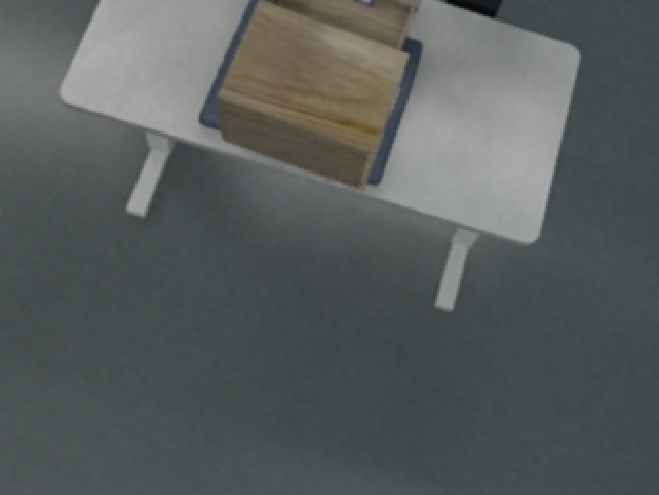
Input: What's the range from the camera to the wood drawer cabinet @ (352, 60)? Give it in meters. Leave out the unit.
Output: 1.90
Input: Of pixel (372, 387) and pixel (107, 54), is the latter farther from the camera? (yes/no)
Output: no
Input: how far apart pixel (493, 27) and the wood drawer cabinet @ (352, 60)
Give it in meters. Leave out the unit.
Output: 0.54
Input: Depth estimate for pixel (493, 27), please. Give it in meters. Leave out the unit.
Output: 2.25
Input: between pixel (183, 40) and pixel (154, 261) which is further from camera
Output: pixel (154, 261)
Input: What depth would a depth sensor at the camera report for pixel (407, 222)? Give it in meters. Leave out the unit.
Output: 2.85
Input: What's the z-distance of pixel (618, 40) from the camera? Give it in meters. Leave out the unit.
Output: 3.14
